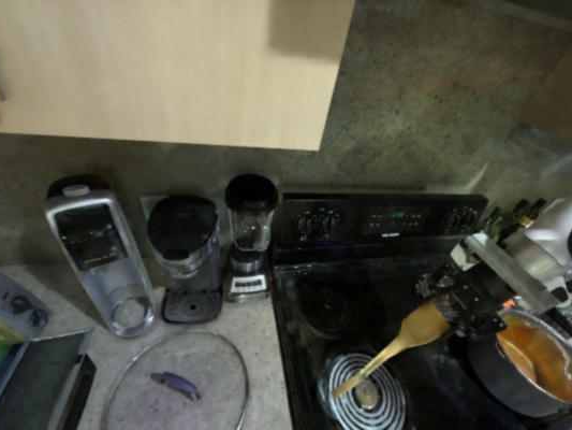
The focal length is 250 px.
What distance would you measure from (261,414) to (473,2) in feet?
3.502

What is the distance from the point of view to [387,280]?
90.5 cm

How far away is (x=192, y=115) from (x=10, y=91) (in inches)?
6.94

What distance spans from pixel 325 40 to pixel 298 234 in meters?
0.532

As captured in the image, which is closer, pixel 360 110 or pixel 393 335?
pixel 360 110

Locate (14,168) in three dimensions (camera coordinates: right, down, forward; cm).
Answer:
(-62.8, -10.8, 62.2)

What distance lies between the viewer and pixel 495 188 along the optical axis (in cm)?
99.8

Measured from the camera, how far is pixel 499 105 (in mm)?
740

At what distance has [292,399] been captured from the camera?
2.127ft

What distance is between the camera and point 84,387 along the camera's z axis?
1.849 ft

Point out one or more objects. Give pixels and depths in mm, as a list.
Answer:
- flat wooden spatula (428, 325): 493 mm
- blender (251, 195): 626 mm
- coffee maker drip tray (193, 303): 770 mm
- pot (530, 401): 574 mm
- sparkling water maker (96, 261): 522 mm

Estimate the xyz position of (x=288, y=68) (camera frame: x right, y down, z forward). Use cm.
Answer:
(0.4, -17.8, 30.7)

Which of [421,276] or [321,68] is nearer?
[321,68]

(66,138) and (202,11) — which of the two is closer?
(202,11)

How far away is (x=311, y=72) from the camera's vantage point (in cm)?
31.5

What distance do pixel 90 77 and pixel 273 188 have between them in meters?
0.425

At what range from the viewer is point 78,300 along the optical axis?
75.6cm

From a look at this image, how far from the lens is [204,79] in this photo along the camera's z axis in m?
0.300
